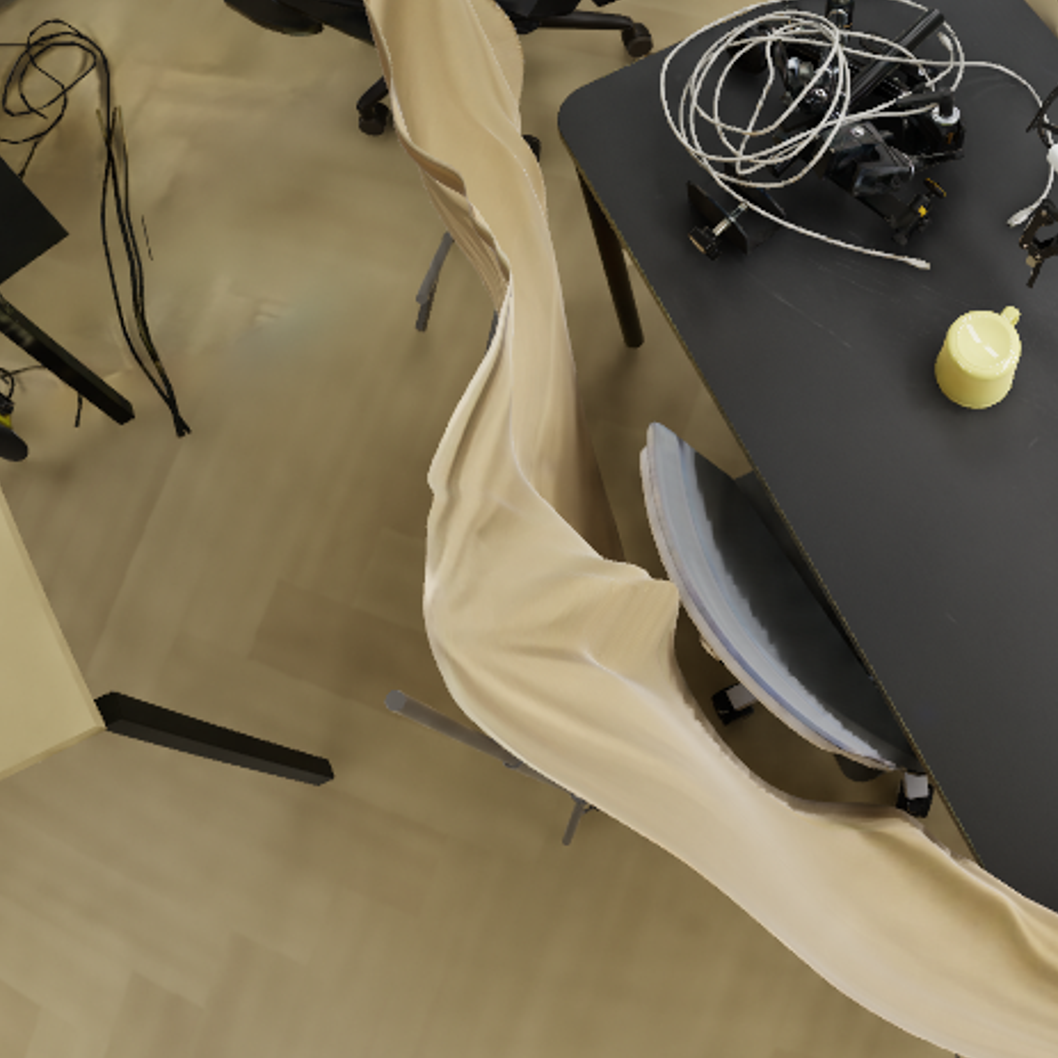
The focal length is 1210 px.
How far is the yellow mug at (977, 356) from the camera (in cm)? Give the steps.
Physical size ≈ 11.7 cm
Edge pixels: (963, 406), (991, 312)
Apparent size = sqrt((991 - 963)^2 + (406 - 312)^2) = 98 px
Distance from the camera = focal length * physical size / apparent size = 1210 * 11.7 / 98 = 144.5 cm
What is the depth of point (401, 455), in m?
2.24
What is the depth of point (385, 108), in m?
2.50
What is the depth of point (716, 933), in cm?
185.5
